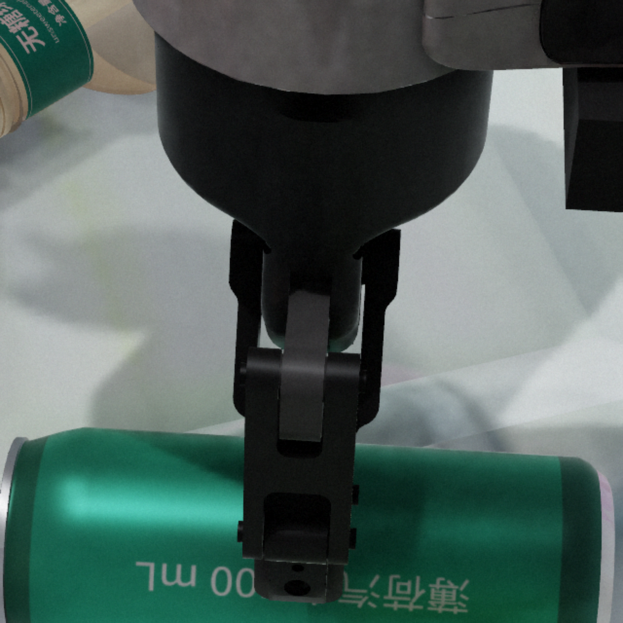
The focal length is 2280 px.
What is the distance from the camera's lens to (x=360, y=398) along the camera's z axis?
527mm

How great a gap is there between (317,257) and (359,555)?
12.9 centimetres

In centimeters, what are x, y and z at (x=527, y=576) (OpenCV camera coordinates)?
(5.7, 7.0, 60.0)

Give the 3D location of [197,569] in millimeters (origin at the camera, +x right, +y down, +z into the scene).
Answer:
(-30, 68, 602)

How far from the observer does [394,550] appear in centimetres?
60.1

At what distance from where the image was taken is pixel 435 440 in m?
0.702

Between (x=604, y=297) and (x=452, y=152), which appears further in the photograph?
(x=604, y=297)

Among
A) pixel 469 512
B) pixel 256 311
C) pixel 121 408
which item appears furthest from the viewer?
pixel 121 408

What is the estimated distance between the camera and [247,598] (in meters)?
0.603

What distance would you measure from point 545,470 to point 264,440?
14.5 cm

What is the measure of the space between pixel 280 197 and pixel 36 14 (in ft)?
0.988

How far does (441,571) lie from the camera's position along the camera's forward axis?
1.970 feet

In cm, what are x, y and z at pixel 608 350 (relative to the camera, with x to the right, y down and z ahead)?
(9.5, 1.3, 72.7)

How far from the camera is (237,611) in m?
0.605

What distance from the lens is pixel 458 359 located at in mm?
726

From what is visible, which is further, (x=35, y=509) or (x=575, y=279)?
(x=575, y=279)

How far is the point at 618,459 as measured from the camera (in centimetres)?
69.9

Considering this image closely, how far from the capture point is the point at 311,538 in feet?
1.685

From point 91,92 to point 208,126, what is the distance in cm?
33.4

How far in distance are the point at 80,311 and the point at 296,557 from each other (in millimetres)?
238

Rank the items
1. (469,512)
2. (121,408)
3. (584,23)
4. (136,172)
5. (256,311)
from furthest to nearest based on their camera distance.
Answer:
(136,172)
(121,408)
(469,512)
(256,311)
(584,23)

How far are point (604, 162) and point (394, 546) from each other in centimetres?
17.2

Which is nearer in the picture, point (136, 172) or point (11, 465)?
point (11, 465)
